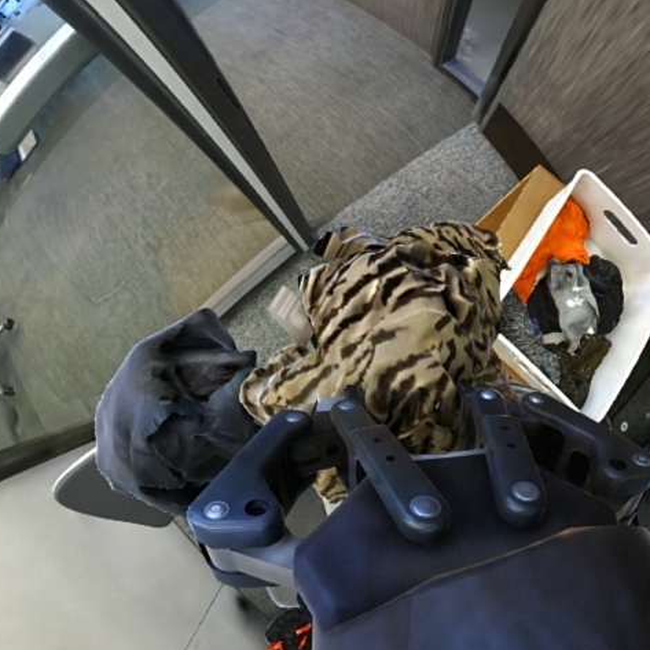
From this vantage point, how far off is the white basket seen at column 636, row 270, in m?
0.556 meters
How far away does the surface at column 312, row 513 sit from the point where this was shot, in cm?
61.4 centimeters
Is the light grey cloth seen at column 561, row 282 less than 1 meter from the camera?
yes
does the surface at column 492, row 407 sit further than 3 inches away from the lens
yes
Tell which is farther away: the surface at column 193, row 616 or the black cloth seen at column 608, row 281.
the surface at column 193, row 616
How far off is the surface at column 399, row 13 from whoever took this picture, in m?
1.222 meters
